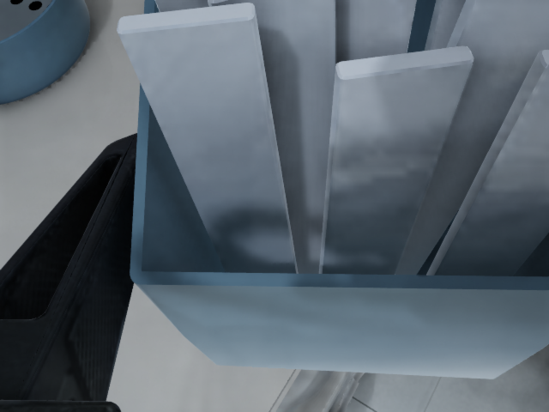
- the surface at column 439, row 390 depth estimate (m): 1.120
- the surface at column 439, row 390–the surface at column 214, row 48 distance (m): 1.159
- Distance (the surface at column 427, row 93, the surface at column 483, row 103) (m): 0.024
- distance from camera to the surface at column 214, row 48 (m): 0.073
